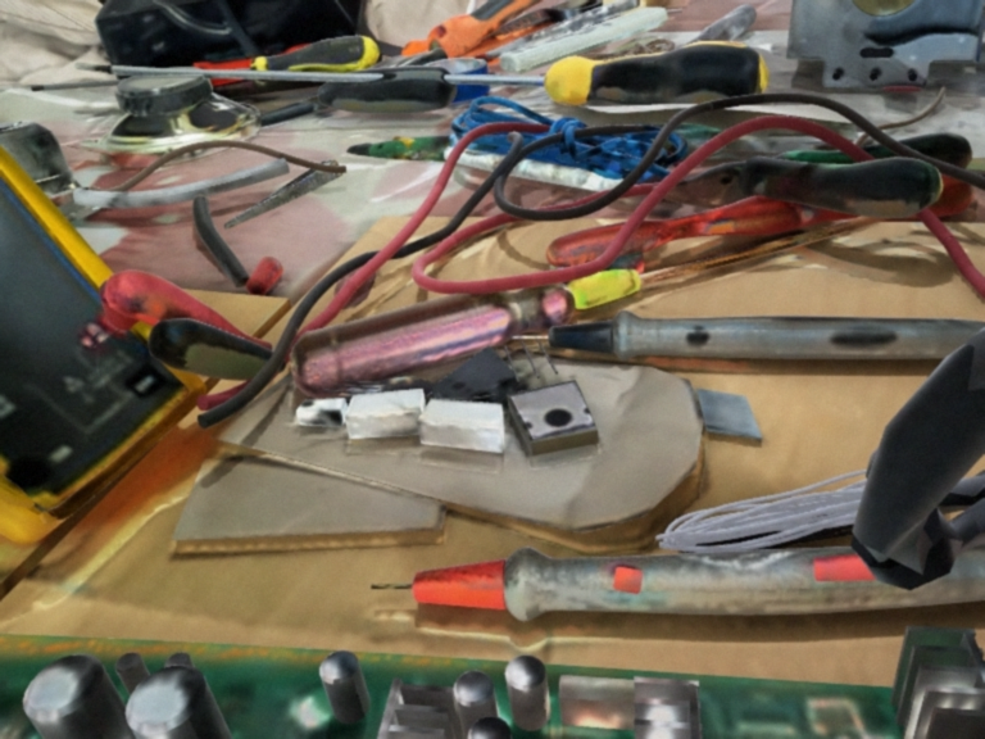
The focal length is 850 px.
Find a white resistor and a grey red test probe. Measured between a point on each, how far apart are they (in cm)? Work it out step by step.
White resistor: pixel (361, 425), depth ~ 25.1 cm
Grey red test probe: pixel (813, 579), depth ~ 18.3 cm
Difference in the image plane ~ 11.2 cm
Depth difference = 25.1 - 18.3 = 6.8 cm
Distance = sqrt(difference in the image plane**2 + depth difference**2) = sqrt(11.2**2 + 6.8**2) = 13.1 cm
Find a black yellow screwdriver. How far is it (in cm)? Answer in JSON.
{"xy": [709, 77], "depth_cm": 46.0}
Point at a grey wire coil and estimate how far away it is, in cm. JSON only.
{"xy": [745, 533], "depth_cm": 20.6}
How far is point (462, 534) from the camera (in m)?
0.220
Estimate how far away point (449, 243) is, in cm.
35.3
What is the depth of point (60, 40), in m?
0.728
